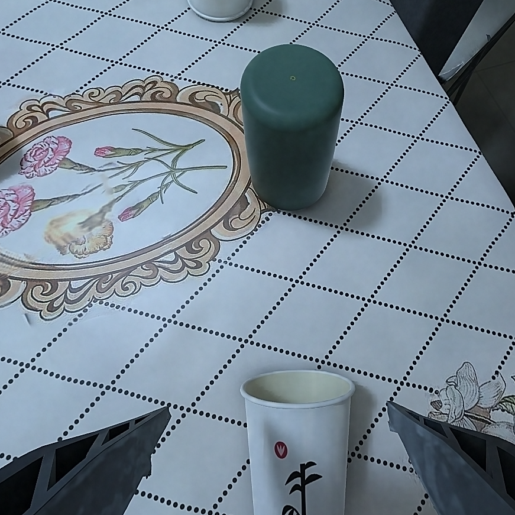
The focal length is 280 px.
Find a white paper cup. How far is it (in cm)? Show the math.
Position in the image: (282, 468)
Edge pixels: (249, 455), (347, 455)
Apparent span = 347 - 249 = 98 px
Real span: about 5.7 cm
Depth = focal length * real span / apparent span = 280 * 5.7 / 98 = 16.3 cm
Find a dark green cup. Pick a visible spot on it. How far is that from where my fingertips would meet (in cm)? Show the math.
Where the fingertips would meet: at (280, 425), depth: about 10.8 cm
Dark green cup: at (277, 123), depth: about 15.9 cm
Ahead = object depth - fingertip depth = 15.9 - 10.8 = 5.1 cm
Right of the fingertips: about -0.5 cm
Down from the fingertips: about -14.0 cm
Straight-line distance = sqrt(ahead^2 + right^2 + down^2) = sqrt(5.1^2 + (-0.5)^2 + (-14.0)^2) = 14.9 cm
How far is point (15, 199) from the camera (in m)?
0.25
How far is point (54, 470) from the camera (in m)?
0.07
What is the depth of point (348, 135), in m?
0.28
